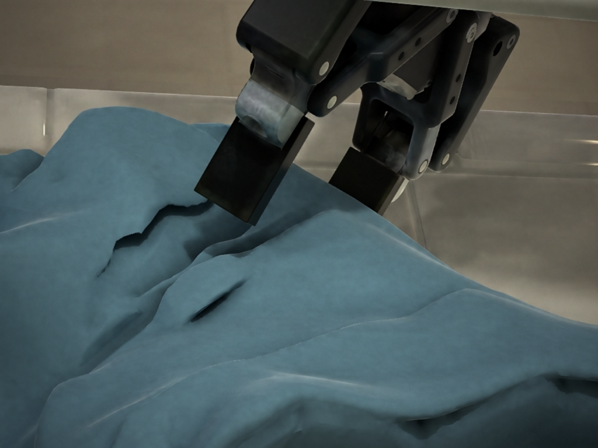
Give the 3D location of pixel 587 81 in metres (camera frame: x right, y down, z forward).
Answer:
(0.377, -0.186, 2.258)

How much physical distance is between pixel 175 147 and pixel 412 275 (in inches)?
3.80

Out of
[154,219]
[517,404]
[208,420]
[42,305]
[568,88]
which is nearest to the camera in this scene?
[208,420]

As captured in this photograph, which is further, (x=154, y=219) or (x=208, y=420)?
(x=154, y=219)

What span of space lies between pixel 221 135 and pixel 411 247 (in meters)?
0.08

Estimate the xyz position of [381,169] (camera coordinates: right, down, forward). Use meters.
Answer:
(0.028, -0.019, 0.599)

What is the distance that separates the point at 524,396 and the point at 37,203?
0.17 meters

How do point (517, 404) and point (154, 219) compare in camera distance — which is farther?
point (154, 219)

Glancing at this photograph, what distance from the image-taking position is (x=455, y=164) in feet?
2.19

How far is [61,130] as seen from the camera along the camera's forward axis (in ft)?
2.13

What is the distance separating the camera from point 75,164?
54.6cm

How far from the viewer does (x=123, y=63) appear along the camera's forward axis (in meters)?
2.15

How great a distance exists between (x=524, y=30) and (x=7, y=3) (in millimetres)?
686

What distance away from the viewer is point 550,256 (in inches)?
25.02

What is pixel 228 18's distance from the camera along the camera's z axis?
7.384 ft

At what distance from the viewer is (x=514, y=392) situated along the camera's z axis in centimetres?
46.3

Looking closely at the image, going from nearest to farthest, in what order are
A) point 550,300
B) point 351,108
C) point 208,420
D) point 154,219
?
point 208,420
point 154,219
point 550,300
point 351,108

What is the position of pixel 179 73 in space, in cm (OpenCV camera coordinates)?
(-14.9, -18.7, 215.3)

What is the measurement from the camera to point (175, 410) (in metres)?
0.43

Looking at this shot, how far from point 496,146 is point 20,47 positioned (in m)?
1.54

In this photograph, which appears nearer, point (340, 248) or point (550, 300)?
point (340, 248)

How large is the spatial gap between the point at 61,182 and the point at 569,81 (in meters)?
1.77

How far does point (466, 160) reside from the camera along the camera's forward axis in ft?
2.20
